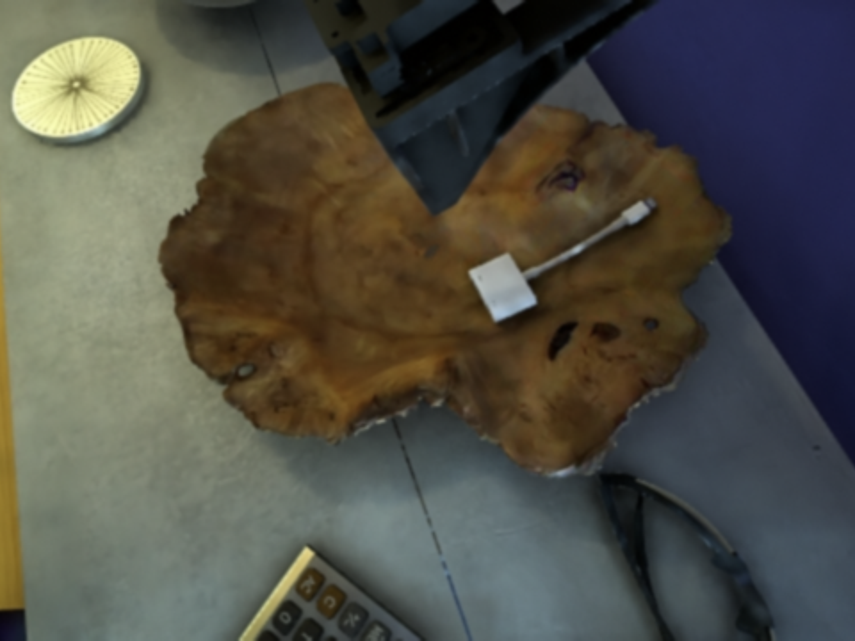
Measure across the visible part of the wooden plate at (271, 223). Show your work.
Actual size: about 29.1 cm
Edges: (167, 236), (692, 311)
Size in the image = sqrt((692 - 167)^2 + (311 - 236)^2) = 530 px
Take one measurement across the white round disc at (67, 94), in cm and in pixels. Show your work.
Actual size: about 10.3 cm
Edges: (17, 120), (138, 59)
Size in the image = sqrt((138 - 17)^2 + (120 - 59)^2) = 136 px
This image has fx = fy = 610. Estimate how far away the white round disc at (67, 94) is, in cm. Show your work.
Distance = focal length * actual size / size in the image = 610 * 10.3 / 136 = 46.2 cm
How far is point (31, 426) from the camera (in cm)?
37.4
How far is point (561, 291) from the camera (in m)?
0.358
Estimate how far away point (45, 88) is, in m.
0.480
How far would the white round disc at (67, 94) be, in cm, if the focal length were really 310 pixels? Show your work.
Distance = focal length * actual size / size in the image = 310 * 10.3 / 136 = 23.5 cm
